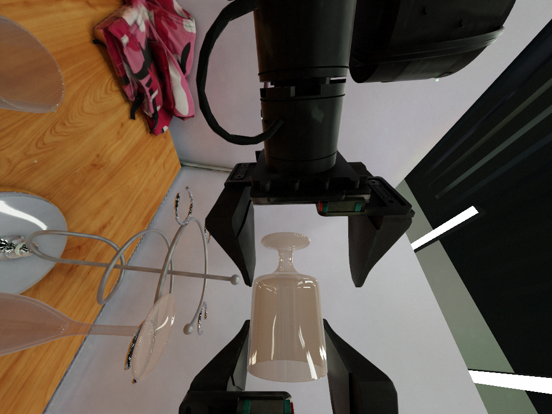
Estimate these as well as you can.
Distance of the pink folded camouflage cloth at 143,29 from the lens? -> 363 mm.
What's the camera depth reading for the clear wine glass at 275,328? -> 142 mm.
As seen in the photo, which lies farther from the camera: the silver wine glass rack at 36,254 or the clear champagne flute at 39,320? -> The silver wine glass rack.
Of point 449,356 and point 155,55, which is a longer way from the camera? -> Point 449,356.
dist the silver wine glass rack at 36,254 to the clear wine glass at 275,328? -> 320 mm.
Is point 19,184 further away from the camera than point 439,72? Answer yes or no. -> Yes.
